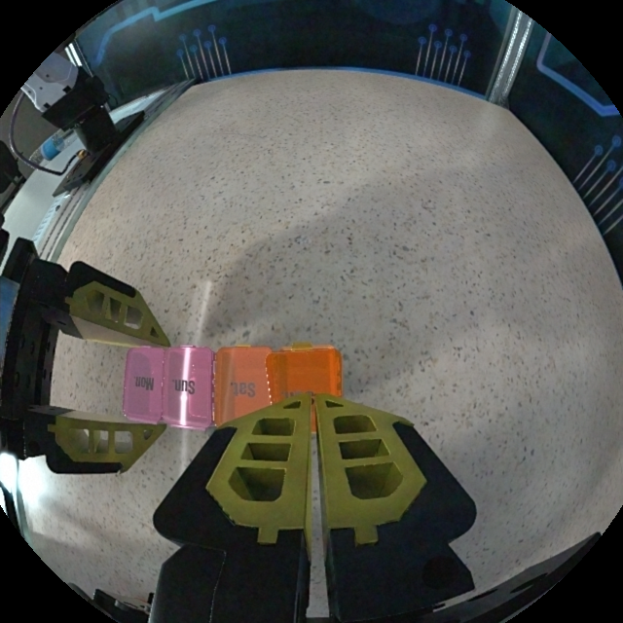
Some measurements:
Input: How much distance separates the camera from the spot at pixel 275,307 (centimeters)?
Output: 14.8 cm
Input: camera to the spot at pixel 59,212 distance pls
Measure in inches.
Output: 8.5 in
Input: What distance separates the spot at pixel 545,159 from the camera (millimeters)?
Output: 234 mm
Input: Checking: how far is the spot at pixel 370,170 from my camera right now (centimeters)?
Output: 19.3 cm
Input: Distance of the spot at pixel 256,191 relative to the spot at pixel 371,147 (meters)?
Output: 0.124 m
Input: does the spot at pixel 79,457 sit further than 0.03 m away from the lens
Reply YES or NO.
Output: YES
